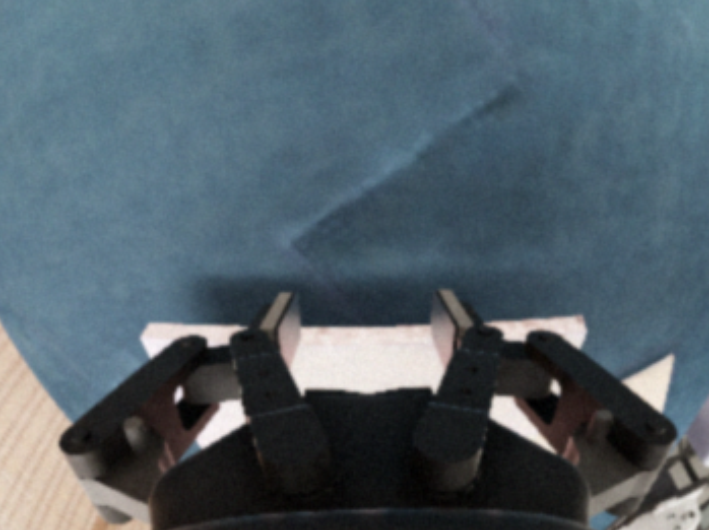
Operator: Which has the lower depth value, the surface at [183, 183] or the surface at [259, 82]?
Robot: The surface at [259, 82], by the look of it.
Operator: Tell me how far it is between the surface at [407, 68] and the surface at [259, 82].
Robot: Around 0.066 m.
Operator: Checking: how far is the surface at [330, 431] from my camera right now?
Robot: That's 0.073 m.
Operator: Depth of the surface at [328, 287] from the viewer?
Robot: 0.205 m.
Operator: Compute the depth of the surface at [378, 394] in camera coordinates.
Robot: Roughly 0.087 m.
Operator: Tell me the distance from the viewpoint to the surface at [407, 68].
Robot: Looks like 0.148 m.
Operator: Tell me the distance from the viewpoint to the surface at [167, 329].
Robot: It's about 0.164 m away.
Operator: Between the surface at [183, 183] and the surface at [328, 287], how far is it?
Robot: Somewhere around 0.094 m.
